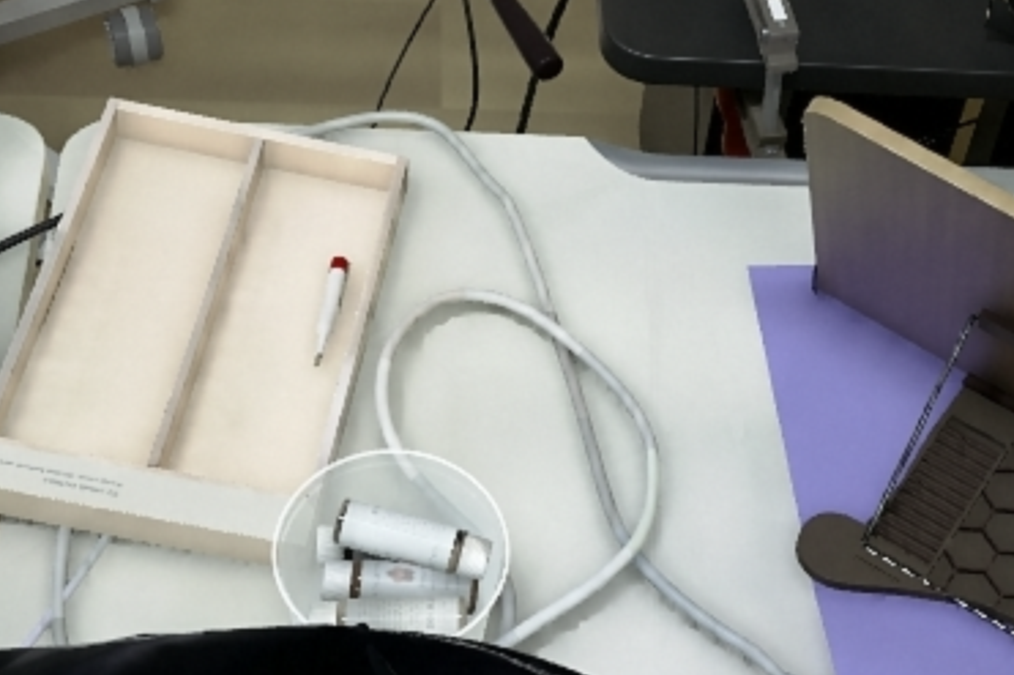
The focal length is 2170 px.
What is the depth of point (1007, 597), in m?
1.185
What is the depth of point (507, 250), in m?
1.311
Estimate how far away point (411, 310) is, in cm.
123.9
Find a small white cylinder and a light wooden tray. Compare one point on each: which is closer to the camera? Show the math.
Small white cylinder: at (370, 586), depth: about 109.4 cm
Light wooden tray: at (228, 389), depth: about 121.3 cm
Depths: 109.4 < 121.3
Closer to the camera: small white cylinder
